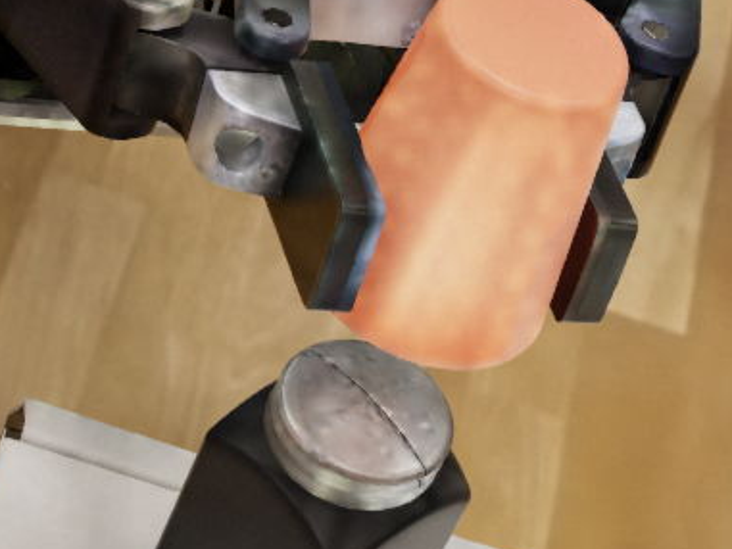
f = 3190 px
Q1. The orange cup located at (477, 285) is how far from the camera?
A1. The orange cup located at (477, 285) has a depth from the camera of 48.2 cm.

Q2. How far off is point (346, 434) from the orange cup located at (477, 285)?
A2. The orange cup located at (477, 285) and point (346, 434) sit about 5.3 cm from each other.

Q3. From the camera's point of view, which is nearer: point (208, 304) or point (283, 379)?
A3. Between point (208, 304) and point (283, 379), the one that comes first in depth is point (283, 379).

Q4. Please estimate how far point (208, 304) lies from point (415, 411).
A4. The segment joining point (208, 304) and point (415, 411) has a length of 26.6 cm.

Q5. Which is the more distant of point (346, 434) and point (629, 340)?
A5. Measured from the camera, the farther of point (346, 434) and point (629, 340) is point (629, 340).

